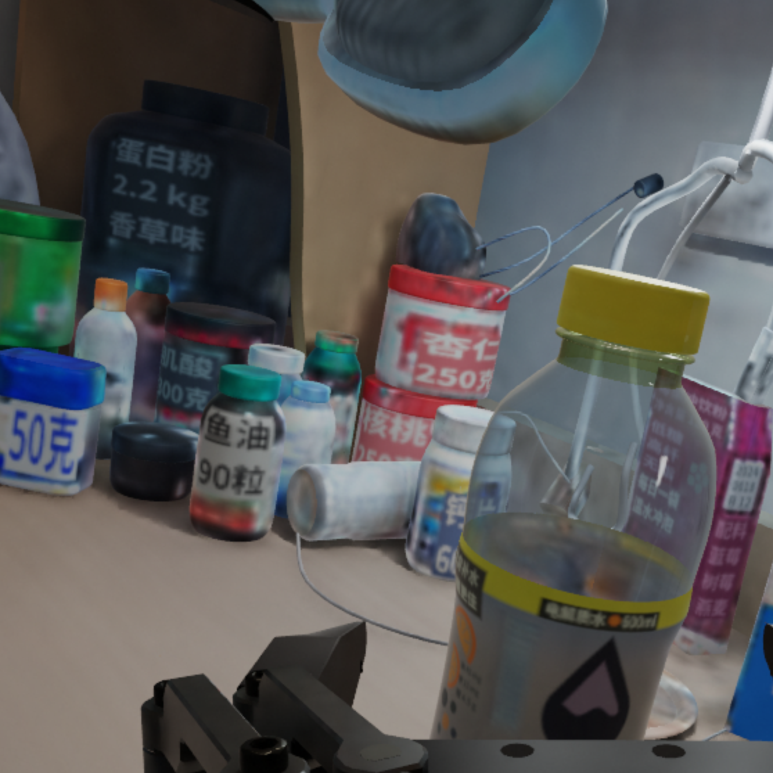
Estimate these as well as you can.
To grab point (363, 14), do I steer left or right?
Options: left | right
=> left
Determine whether the gripper is lined up with the clear bottle at (572, 457) to a tolerance of 10 mm.
Options: Yes | No
=> No
How far does the TCP still need to travel forward to reach the level of the clear bottle at (572, 457)?
Options: 255 mm | 39 mm | 73 mm | 136 mm
=> 39 mm
Distance from the jaw tips to point (363, 14) along the approach axis?
Options: 71 mm | 32 mm | 22 mm | 48 mm
=> 22 mm
